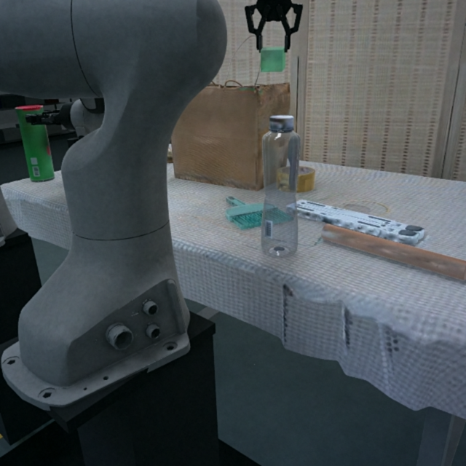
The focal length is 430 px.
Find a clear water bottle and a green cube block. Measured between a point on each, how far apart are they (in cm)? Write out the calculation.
Clear water bottle: at (280, 237), depth: about 71.5 cm
Green cube block: at (268, 59), depth: about 103.1 cm
Offset in the image plane: about 42.6 cm
Depth offset = 103.1 - 71.5 = 31.6 cm
Total distance = sqrt(offset in the image plane^2 + depth offset^2) = sqrt(42.6^2 + 31.6^2) = 53.0 cm
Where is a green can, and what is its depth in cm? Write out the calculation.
Pixel: (28, 132)
Edge pixels: (28, 105), (42, 181)
Apparent size = sqrt((42 - 28)^2 + (181 - 105)^2) = 77 px
Actual size: about 21.3 cm
Depth = focal length * actual size / apparent size = 430 * 21.3 / 77 = 118.9 cm
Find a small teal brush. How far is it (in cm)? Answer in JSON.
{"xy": [253, 214], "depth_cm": 92.3}
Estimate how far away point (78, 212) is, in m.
0.442
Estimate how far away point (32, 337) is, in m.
0.435
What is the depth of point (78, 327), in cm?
42.5
